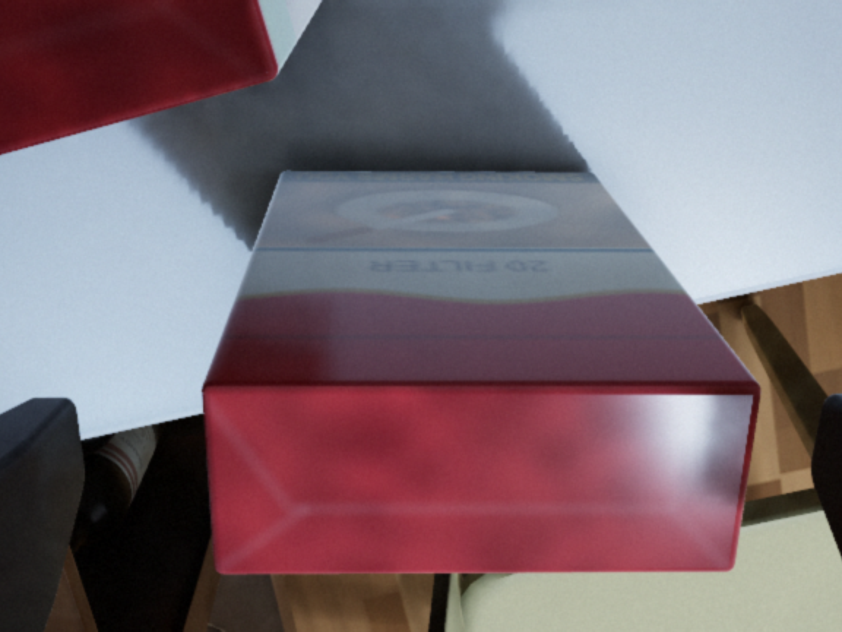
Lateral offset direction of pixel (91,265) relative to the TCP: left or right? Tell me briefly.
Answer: Left!
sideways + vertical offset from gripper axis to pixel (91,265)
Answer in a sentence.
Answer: Go 2.3 inches to the left and 0.4 inches down.
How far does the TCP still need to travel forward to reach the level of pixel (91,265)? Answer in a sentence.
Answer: That'd be 3.2 inches.
